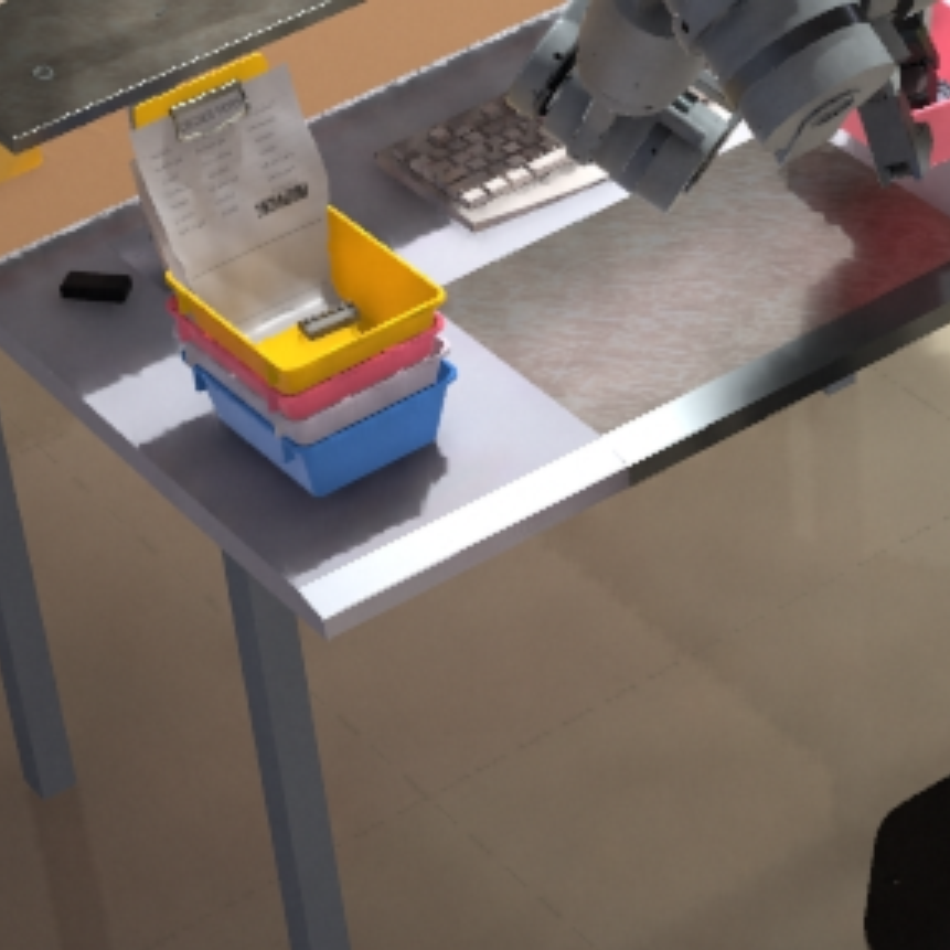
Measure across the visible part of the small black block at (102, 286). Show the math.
Actual size: about 6.1 cm
Endpoints: (63, 284), (132, 289)
Size in pixels = sqrt((132 - 63)^2 + (289 - 284)^2) = 69 px
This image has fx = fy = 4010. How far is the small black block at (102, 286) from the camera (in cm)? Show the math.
Depth = focal length * actual size / size in pixels = 4010 * 6.1 / 69 = 354.5 cm
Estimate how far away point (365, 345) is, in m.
3.104
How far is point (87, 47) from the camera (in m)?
3.300
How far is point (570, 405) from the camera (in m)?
3.241
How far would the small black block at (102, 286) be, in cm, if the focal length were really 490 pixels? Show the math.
Depth = focal length * actual size / size in pixels = 490 * 6.1 / 69 = 43.3 cm
